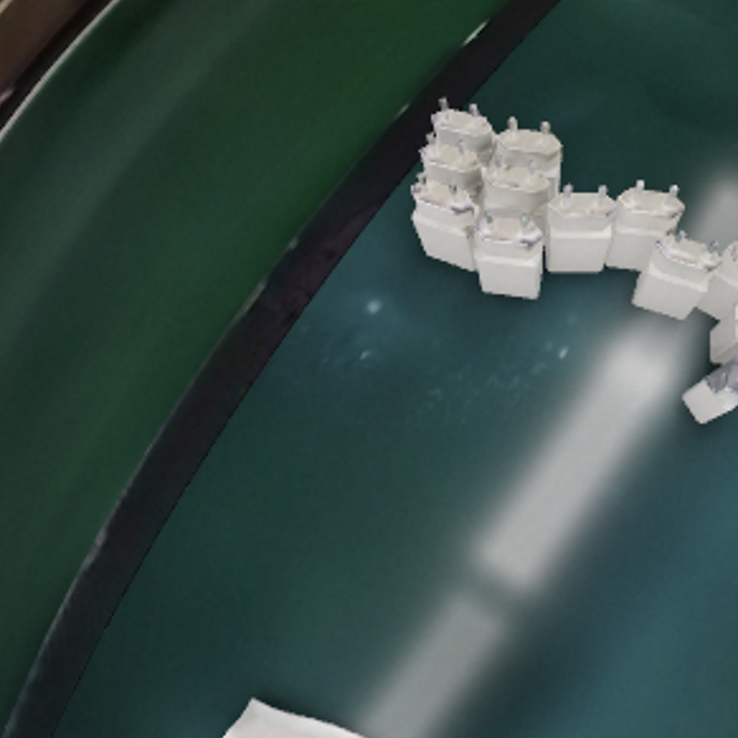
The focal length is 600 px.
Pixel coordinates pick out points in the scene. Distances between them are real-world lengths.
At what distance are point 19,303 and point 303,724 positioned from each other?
1.349 ft

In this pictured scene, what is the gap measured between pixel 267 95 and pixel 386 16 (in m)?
0.119

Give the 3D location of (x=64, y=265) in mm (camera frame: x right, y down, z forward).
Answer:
(-265, -87, 471)

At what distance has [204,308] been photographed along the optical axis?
0.421 m

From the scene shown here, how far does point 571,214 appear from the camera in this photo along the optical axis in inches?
11.52

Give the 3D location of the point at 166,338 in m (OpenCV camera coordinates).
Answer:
(-0.149, -0.022, 0.424)

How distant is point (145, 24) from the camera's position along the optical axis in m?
0.526

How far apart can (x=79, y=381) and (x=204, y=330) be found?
119 mm

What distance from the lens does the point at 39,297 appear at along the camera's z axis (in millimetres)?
472

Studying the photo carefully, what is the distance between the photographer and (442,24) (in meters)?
0.430

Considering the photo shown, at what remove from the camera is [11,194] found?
51.8cm

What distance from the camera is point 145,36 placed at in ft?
1.705

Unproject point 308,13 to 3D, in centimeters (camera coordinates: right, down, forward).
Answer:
(-6.7, -31.0, 46.8)

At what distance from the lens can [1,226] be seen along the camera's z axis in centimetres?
51.0

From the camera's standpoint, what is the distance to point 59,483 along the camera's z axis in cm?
42.6
